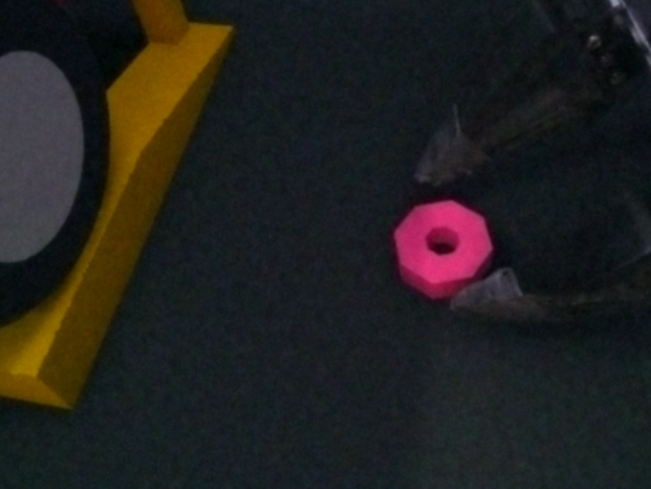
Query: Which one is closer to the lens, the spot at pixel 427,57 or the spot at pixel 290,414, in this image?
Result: spot at pixel 290,414
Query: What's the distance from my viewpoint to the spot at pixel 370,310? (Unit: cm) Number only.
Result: 27
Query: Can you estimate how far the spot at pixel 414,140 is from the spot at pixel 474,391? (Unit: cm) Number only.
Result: 11
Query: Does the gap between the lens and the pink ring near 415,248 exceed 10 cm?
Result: yes
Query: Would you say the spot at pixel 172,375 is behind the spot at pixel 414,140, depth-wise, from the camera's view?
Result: no
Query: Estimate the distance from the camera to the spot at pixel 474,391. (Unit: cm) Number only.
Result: 25
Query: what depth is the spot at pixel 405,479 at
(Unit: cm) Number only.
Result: 24
